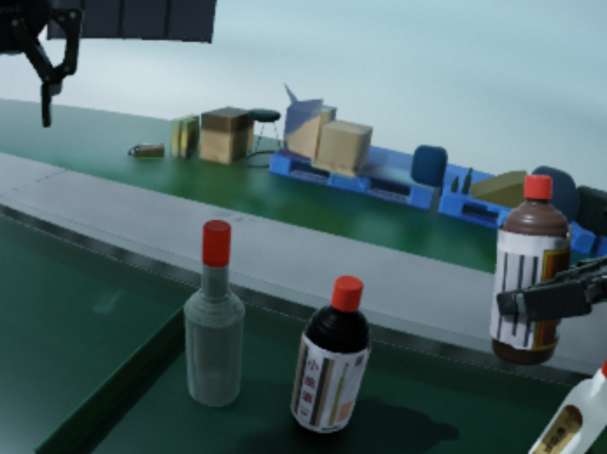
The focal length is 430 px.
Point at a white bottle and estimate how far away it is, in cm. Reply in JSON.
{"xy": [578, 411], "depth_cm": 39.1}
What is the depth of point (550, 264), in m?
0.343
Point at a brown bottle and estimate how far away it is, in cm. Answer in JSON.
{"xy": [523, 243], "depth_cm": 35.0}
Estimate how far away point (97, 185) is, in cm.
106.4
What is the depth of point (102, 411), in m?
0.444
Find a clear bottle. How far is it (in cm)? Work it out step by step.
Position in the image: (221, 334)
Endpoints: (185, 330), (242, 330)
Size in pixels = 242 - 185 = 57 px
Actual size ≈ 6.3 cm
Distance from the camera = focal length · actual size / size in pixels = 430 · 6.3 / 57 = 47.5 cm
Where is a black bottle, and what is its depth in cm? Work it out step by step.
Position in the image: (319, 381)
Endpoints: (297, 365), (361, 378)
Size in pixels = √((361 - 297)² + (378 - 365)²) = 65 px
Actual size ≈ 7.0 cm
Distance from the camera = focal length · actual size / size in pixels = 430 · 7.0 / 65 = 46.3 cm
